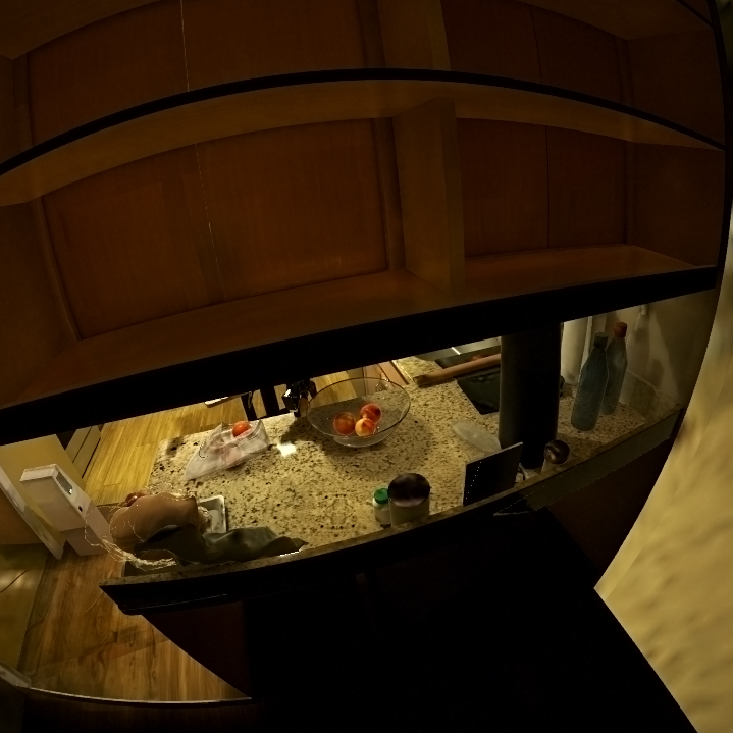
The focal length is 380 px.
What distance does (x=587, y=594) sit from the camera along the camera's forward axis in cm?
129.7

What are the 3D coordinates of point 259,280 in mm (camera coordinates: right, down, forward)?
(-208, -167, 708)

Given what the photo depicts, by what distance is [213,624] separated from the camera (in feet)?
3.204

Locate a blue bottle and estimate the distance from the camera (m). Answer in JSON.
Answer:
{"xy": [595, 369], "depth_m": 0.895}

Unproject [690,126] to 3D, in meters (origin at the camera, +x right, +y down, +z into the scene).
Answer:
(0.810, -0.593, 0.564)

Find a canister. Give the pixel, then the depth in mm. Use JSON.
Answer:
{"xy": [415, 500], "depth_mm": 698}

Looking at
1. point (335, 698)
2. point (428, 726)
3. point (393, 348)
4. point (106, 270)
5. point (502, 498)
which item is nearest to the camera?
point (393, 348)

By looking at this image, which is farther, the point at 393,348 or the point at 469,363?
the point at 469,363

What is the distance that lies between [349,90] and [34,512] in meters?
2.548

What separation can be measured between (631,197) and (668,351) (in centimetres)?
45.9

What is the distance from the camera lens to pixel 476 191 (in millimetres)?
740

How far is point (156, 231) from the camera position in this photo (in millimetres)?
608

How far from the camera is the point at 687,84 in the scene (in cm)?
50.8

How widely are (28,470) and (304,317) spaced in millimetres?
1990

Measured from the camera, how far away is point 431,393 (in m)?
1.270

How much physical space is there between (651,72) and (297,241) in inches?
41.35

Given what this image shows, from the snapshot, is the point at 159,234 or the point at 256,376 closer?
the point at 256,376

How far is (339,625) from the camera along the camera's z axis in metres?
1.275

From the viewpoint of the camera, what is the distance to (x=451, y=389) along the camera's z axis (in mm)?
1273
